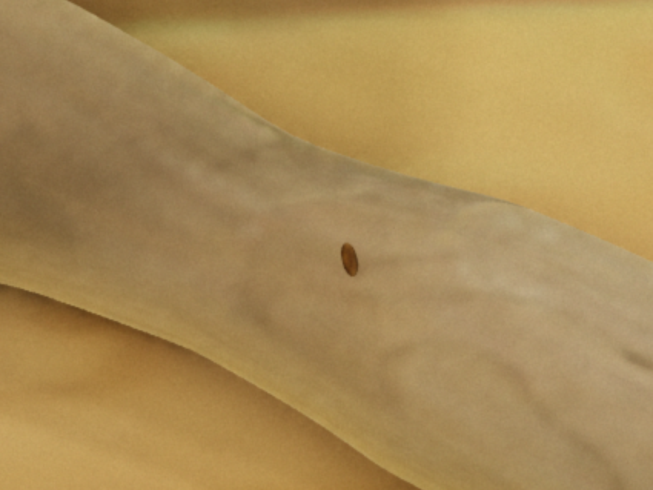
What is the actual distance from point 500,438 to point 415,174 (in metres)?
0.065

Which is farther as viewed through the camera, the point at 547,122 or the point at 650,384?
the point at 547,122

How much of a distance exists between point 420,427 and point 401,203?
29mm

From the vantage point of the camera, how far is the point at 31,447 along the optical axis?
0.591m

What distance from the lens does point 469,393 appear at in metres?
0.554

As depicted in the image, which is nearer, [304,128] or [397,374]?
[397,374]

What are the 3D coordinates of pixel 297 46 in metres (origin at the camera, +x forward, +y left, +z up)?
(0.618, 0.004, 0.028)

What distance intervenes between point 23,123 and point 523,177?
7.6 centimetres

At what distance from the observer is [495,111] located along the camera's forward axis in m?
0.612

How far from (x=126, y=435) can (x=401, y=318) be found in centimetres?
5.3

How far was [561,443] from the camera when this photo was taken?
21.69 inches

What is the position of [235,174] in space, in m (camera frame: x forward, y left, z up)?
(0.569, 0.012, 0.009)

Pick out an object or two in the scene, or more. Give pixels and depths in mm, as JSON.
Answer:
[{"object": "wooden bar", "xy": [205, 243], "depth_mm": 566}]

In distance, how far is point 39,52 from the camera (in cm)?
57.4

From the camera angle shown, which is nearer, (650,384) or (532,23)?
(650,384)

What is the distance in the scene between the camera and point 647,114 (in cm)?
61.2

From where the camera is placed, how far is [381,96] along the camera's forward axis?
24.17 inches

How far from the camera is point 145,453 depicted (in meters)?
0.591
